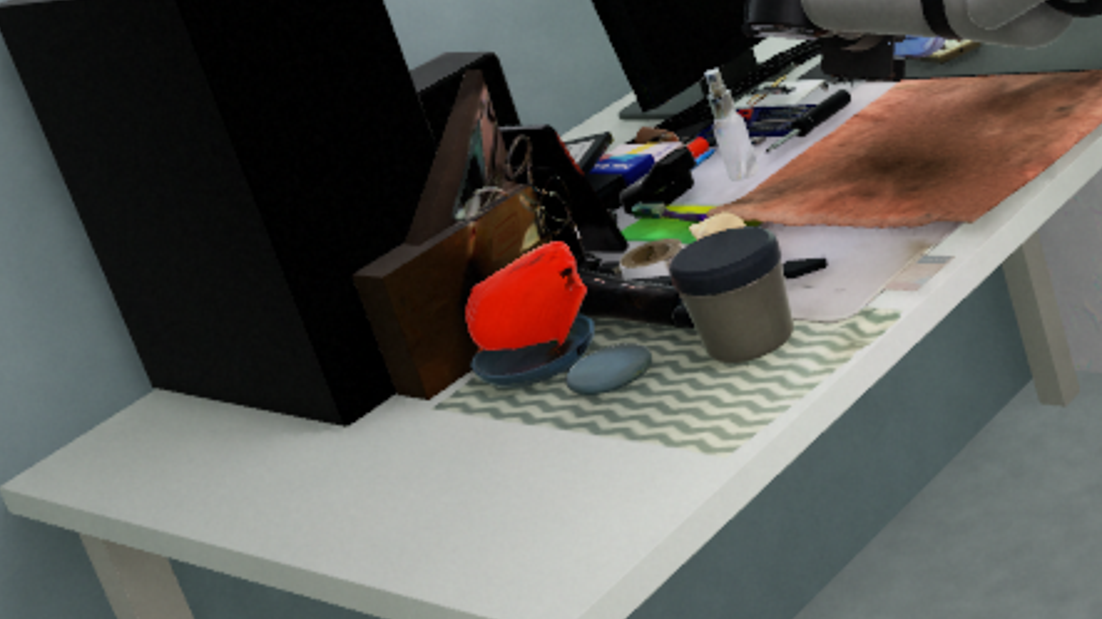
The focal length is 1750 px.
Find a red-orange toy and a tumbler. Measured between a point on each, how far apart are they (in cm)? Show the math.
Red-orange toy: pixel (513, 292), depth ≈ 135.5 cm
Tumbler: pixel (754, 334), depth ≈ 126.5 cm
Offset in the image plane ≈ 18.5 cm
Depth offset = 135.5 - 126.5 = 9.0 cm
Distance = √(offset in the image plane² + depth offset²) = √(18.5² + 9.0²) = 20.6 cm
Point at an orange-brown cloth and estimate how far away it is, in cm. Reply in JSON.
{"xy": [983, 125], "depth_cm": 157.1}
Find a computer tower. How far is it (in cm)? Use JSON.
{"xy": [262, 125], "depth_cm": 132.7}
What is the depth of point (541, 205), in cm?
146.2
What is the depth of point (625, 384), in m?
1.292
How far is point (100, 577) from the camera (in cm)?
152.1
